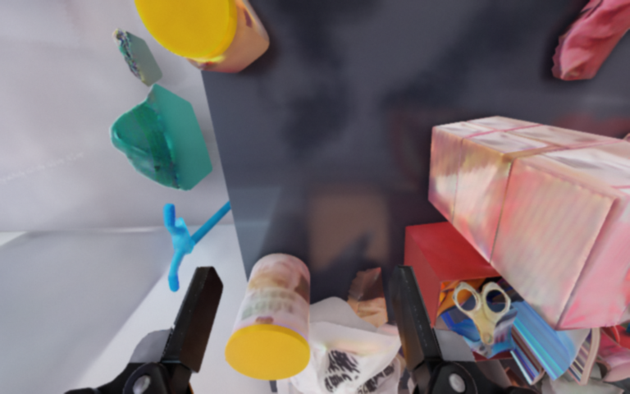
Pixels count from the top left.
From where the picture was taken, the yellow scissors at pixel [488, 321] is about 25.7 centimetres away.
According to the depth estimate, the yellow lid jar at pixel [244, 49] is 19.4 centimetres from the camera.
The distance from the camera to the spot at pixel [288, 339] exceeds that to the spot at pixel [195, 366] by 16.9 centimetres.
